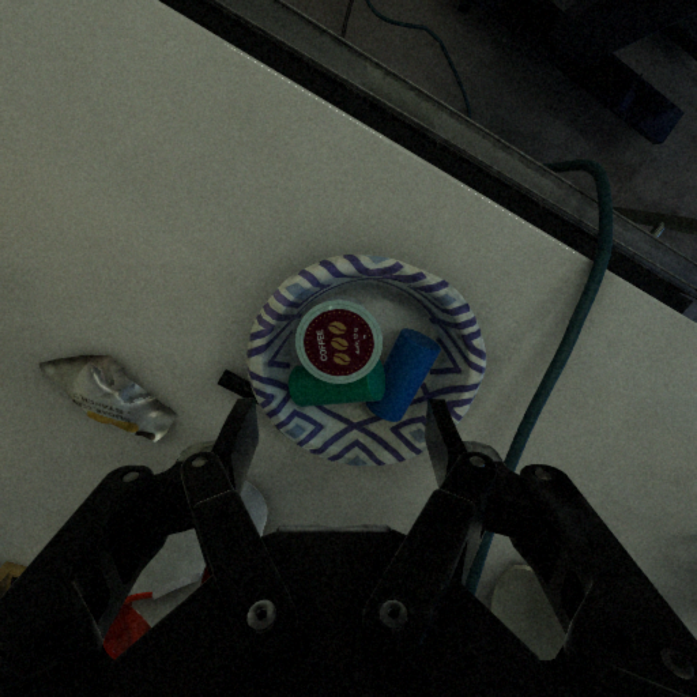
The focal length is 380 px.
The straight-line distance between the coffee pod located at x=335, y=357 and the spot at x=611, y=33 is 91.3 cm.
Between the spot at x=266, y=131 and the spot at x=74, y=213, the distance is 13.1 cm.
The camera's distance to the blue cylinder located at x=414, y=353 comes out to 24.3 cm.
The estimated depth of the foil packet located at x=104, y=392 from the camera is 26.8 cm.
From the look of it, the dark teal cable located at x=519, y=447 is 24.5 cm from the camera.
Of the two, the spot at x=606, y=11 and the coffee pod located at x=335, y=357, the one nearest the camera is the coffee pod located at x=335, y=357.
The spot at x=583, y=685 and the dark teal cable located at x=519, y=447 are 18.3 cm apart.
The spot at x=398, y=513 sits 34.1 cm from the camera.
